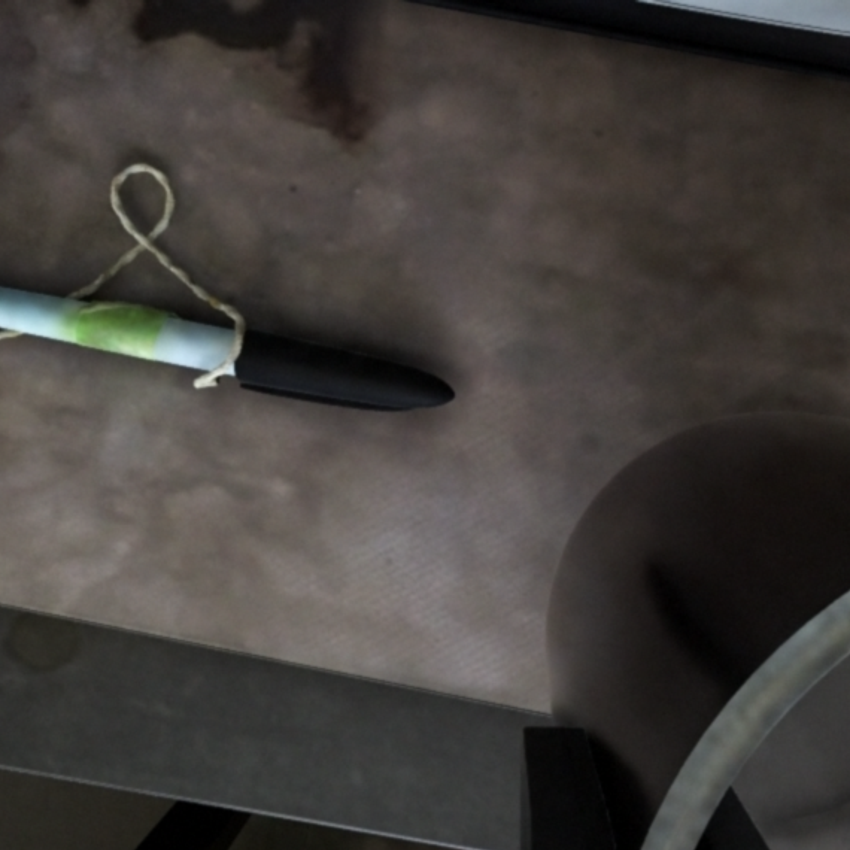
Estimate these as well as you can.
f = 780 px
Lining up the fingers on the string seen at (239,334) means moving them 7.4cm to the left and 5.7cm up.
To face the marker seen at (57,322) head-on, the hand should translate 11.8cm to the left and 6.0cm up.
The camera is separated from the marker seen at (57,322) by 18.4cm.
Measured along the approach axis, the fingertips are short of the string seen at (239,334) by 9.9cm.
